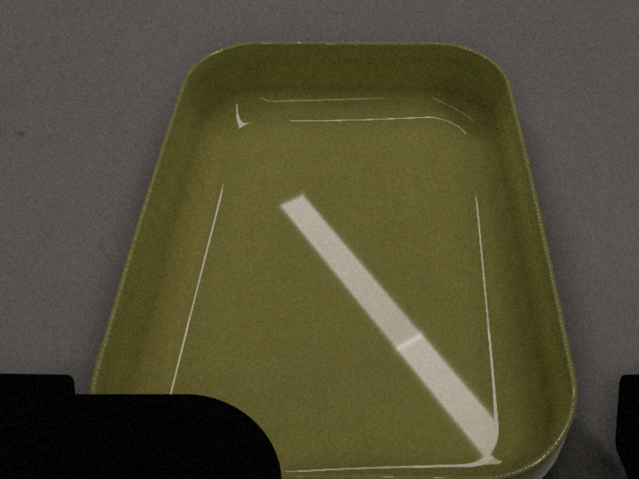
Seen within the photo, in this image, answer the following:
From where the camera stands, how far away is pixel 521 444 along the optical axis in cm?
12.1

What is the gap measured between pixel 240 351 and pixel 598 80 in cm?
13.8

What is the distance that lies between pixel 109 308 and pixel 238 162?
0.051m

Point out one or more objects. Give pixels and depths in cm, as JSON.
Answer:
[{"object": "tray", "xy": [436, 343], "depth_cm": 13.8}]

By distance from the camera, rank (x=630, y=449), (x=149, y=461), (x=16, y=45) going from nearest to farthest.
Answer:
(x=149, y=461)
(x=630, y=449)
(x=16, y=45)

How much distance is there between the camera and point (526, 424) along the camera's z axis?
0.404 ft

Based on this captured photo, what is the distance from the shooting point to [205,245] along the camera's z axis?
0.522 ft

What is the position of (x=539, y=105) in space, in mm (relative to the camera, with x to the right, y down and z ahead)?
(65, -40, 191)

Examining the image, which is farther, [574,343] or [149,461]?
[574,343]

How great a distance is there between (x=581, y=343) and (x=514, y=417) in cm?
2.6

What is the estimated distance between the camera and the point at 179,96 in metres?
0.167

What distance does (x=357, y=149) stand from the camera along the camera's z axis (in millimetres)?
179

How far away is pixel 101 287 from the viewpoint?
15.5 cm

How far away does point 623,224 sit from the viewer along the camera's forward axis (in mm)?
159

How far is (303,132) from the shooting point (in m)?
0.185

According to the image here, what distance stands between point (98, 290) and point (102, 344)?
0.123ft

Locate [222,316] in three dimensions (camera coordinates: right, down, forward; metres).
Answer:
(-0.021, 0.017, 0.146)

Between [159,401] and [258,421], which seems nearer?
[159,401]
